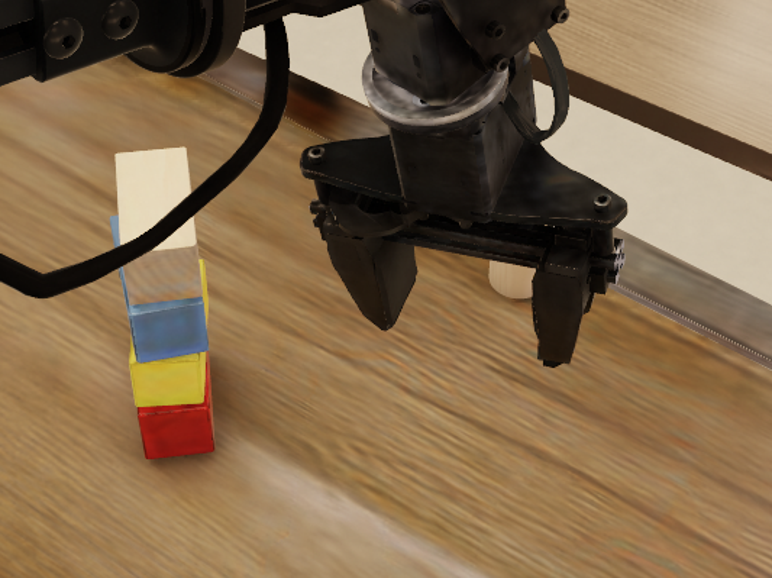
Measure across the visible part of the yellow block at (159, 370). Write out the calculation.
Physical size ≈ 3.1 cm
Edges: (130, 370), (205, 370)
Size in the image = 205 − 130 = 75 px
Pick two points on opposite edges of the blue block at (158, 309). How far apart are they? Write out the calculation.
Physical size ≈ 3.1 cm
Edges: (127, 315), (204, 302)
Size in the image = √((204 − 127)² + (315 − 302)²) = 78 px
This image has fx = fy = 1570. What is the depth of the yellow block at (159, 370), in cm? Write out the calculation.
Depth = focal length × physical size / size in the image = 1570 × 3.1 / 75 = 64.9 cm
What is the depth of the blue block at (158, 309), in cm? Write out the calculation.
Depth = focal length × physical size / size in the image = 1570 × 3.1 / 78 = 62.4 cm
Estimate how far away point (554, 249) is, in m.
0.468
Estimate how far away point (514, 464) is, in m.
0.696
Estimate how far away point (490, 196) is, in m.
0.457
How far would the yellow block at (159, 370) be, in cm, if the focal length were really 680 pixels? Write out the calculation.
Depth = focal length × physical size / size in the image = 680 × 3.1 / 75 = 28.1 cm
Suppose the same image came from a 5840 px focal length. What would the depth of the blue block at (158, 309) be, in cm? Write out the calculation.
Depth = focal length × physical size / size in the image = 5840 × 3.1 / 78 = 232.1 cm
